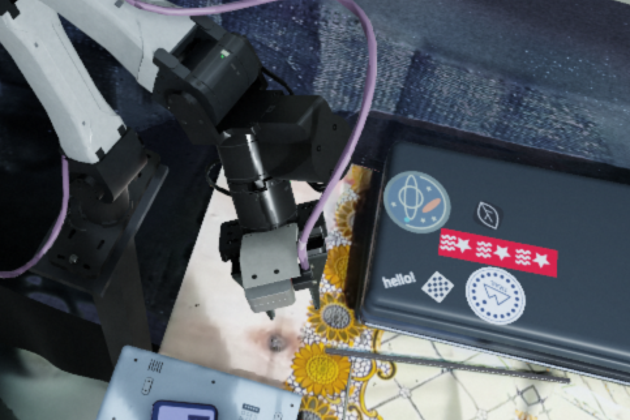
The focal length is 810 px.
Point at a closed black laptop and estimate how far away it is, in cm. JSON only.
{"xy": [577, 279], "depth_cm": 98.7}
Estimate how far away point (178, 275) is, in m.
1.627
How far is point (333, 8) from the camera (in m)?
1.092
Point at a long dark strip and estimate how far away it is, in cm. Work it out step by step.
Location: (346, 352)
Endpoints: (326, 350), (571, 381)
Apparent size = √((571 − 326)² + (381 − 350)²) = 247 px
Real size ≈ 30.1 cm
Depth = focal length × real size ÷ apparent size = 810 × 30.1 ÷ 247 = 98.7 cm
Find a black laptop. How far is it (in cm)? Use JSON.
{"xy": [463, 339], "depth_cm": 98.4}
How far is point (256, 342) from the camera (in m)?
1.007
